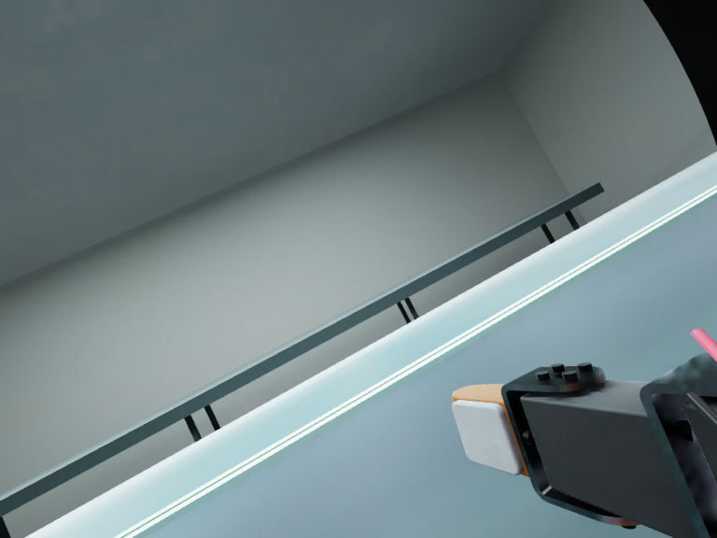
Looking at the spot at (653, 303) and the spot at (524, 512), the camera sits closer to the spot at (524, 512).
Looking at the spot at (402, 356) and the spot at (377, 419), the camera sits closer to the spot at (377, 419).
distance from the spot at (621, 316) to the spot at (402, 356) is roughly 32.2 centimetres
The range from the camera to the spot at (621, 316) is 30.8 centimetres.
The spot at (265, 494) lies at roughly 32.2 centimetres from the camera.
